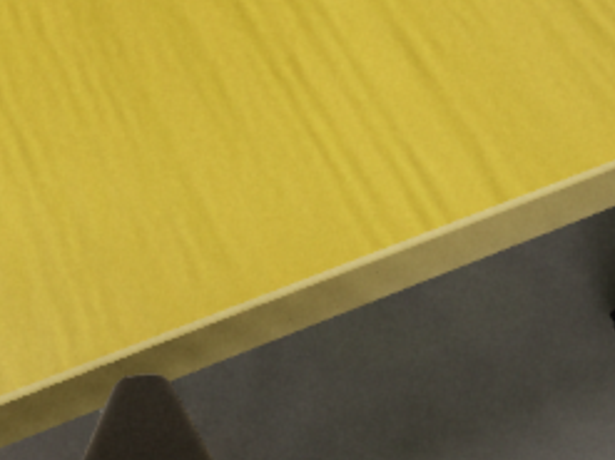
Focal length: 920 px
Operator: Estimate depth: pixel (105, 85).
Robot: ~156mm.
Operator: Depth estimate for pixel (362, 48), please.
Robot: ~169mm.
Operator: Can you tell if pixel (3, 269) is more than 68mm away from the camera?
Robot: Yes.
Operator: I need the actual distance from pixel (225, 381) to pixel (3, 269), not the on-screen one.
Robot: ~788mm.
